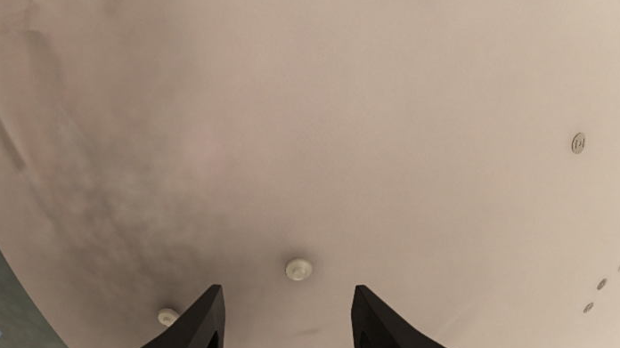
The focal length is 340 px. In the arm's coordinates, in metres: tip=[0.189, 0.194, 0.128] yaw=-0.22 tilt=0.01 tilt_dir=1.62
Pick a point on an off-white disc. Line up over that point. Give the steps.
Off-white disc: pixel (299, 264)
Spot straight below the gripper: (286, 218)
Gap right in the picture ~ 0.007 m
Gap up in the picture ~ -0.021 m
Picture right, in the arm's axes = (cos(yaw), sin(yaw)) = (cos(-0.22), sin(-0.22)) = (0.976, -0.218)
Picture up, in the arm's axes = (-sin(yaw), cos(yaw)) = (0.218, 0.976)
Move = gap right * picture right + gap up * picture up = 0.007 * (0.976, -0.218) + (-0.021) * (0.218, 0.976) = (0.002, -0.022) m
Target = tip + move = (0.189, 0.194) + (0.002, -0.022) = (0.191, 0.172) m
Length of the move = sqrt(0.002**2 + (-0.022)**2) = 0.022 m
Lined up to begin with (within 0.02 m)? 0.022 >= 0.02, so no
